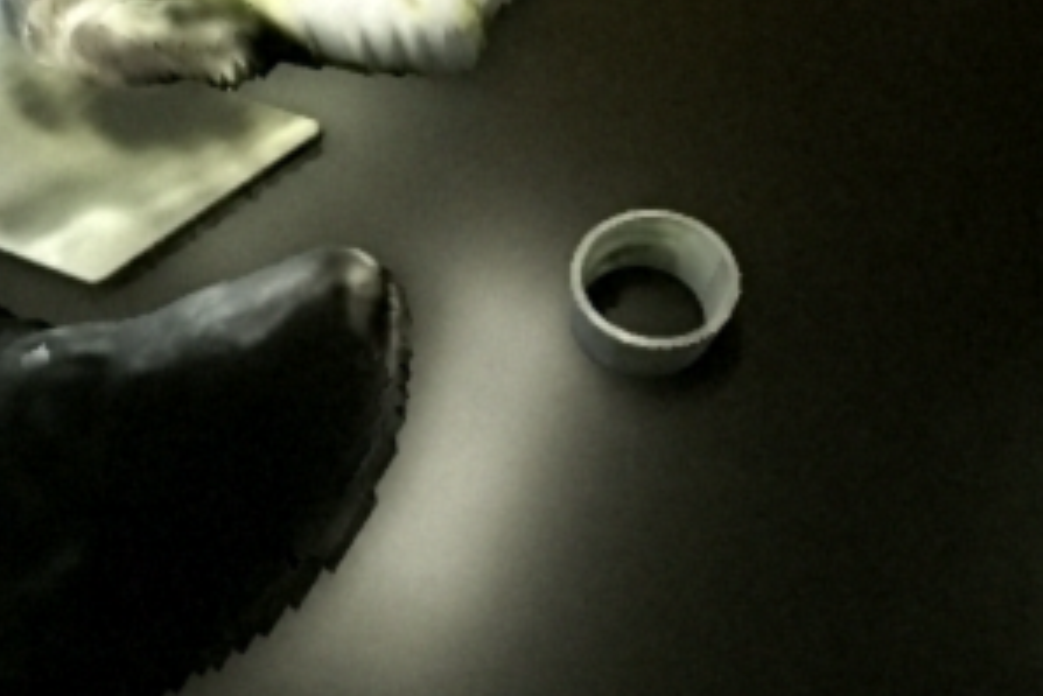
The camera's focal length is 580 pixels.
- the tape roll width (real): 0.09 metres
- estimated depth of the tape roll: 0.34 metres
